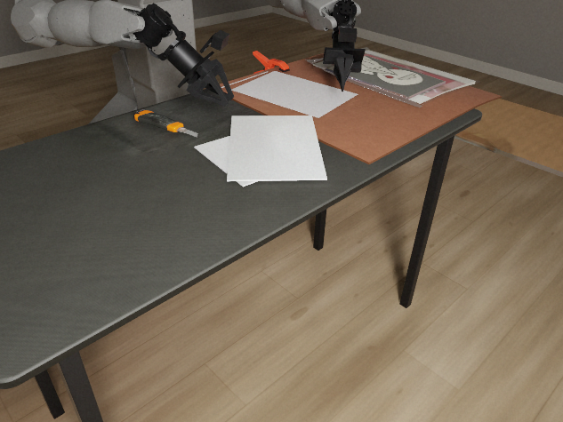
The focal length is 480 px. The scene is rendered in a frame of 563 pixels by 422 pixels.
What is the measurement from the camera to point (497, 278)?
177.4 centimetres

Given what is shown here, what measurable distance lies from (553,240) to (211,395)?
1.509m

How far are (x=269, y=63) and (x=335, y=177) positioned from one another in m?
0.664

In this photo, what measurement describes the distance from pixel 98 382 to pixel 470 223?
5.125ft

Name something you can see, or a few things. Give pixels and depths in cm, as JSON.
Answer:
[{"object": "orange spring clamp", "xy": [269, 63], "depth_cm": 149.6}, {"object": "reddish-brown cutting mat", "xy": [372, 133], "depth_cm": 113.6}, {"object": "large white board", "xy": [285, 145], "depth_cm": 107.1}, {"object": "white sheet", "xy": [311, 99], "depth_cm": 128.6}]

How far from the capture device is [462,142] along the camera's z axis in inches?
104.93

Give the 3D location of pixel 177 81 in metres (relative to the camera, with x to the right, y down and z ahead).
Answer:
(-0.352, -0.439, 1.619)

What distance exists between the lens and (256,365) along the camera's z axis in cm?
143.9

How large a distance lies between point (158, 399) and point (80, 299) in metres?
0.766

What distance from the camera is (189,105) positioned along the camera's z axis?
126.0 centimetres

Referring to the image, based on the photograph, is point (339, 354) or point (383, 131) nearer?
point (383, 131)

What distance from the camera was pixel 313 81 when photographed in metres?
1.408

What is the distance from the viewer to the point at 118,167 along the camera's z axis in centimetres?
99.3

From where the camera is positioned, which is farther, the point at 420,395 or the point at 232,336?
the point at 232,336

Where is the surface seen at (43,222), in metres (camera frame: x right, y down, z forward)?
(-0.416, 0.020, 0.835)

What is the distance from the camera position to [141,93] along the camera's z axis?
65.44 inches

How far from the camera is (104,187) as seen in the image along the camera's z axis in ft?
3.057

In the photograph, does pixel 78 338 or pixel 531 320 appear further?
pixel 531 320
